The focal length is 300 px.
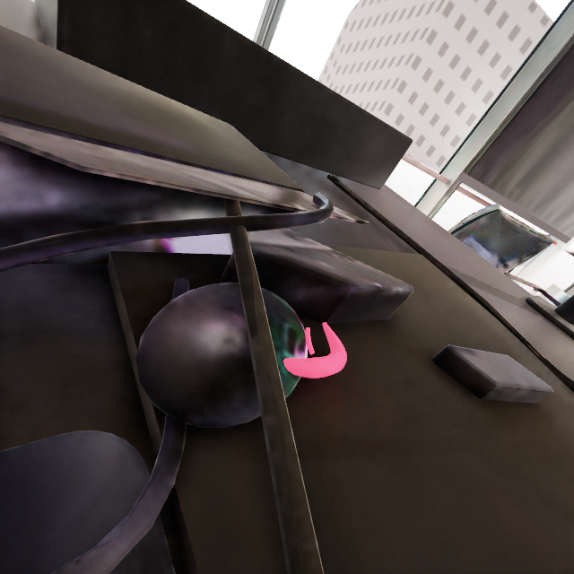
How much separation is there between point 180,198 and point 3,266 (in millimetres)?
55

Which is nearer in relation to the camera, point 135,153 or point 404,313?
point 135,153

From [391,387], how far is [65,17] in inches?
12.19

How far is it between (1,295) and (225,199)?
0.238 ft

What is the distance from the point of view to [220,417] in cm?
7.4

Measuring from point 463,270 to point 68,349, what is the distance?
1.279 ft

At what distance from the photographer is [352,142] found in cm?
41.4

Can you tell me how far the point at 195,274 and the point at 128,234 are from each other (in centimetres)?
4.1

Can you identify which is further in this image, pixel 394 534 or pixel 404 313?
pixel 404 313

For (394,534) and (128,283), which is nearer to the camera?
(394,534)

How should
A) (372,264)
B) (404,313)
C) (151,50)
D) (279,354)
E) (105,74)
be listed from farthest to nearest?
(151,50), (372,264), (404,313), (105,74), (279,354)

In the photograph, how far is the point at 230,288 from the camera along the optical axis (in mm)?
102

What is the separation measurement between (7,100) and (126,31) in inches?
8.29

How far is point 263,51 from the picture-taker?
282 millimetres

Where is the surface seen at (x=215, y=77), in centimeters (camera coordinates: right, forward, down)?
(-6.6, 27.7, -19.3)

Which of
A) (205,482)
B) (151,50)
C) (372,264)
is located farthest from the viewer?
(151,50)

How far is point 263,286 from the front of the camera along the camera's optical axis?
121 mm

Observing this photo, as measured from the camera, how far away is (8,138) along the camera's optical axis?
6.9 centimetres

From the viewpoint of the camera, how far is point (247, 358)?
0.082 meters

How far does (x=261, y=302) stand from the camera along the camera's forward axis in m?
0.074

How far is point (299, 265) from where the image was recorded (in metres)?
0.118

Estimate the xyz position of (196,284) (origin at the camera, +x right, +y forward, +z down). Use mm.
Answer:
(-35, 117, -1)

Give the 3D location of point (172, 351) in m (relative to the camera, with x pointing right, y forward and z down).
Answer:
(-0.029, 0.076, 0.016)
